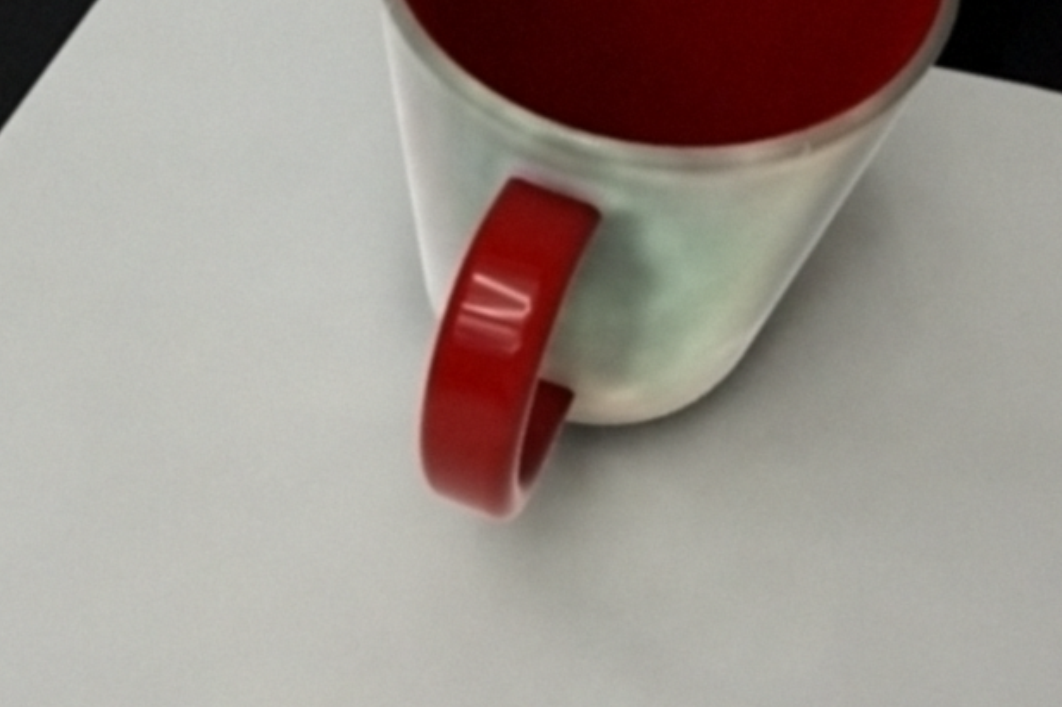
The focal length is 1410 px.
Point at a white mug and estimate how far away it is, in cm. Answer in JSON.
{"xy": [637, 178], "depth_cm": 19.7}
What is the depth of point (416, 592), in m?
0.27
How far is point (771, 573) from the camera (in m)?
0.27
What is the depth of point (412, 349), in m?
0.30
